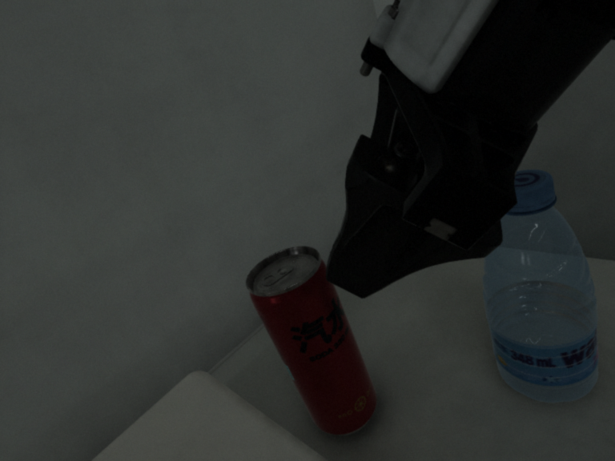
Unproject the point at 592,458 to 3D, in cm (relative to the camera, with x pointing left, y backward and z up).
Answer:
(-17.4, -23.1, -13.9)

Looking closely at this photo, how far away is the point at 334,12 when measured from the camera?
495 mm

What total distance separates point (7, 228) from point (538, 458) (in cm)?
41.0

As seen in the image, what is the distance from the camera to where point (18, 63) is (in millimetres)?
289

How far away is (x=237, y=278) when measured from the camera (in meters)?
0.43

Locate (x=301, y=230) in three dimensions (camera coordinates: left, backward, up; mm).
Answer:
(8, -492, -1)

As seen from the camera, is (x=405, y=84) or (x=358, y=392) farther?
(x=358, y=392)

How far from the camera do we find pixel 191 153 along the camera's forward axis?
1.265ft

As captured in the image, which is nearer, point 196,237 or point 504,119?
point 504,119

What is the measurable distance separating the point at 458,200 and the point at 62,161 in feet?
1.08

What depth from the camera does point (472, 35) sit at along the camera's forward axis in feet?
0.35

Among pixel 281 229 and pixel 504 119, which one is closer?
pixel 504 119

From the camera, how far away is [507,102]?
11.6 cm

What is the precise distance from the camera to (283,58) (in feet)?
1.47

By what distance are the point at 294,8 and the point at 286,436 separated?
1.513 feet

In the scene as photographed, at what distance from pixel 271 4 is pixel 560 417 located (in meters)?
0.47

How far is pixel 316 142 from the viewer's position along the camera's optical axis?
0.50 meters
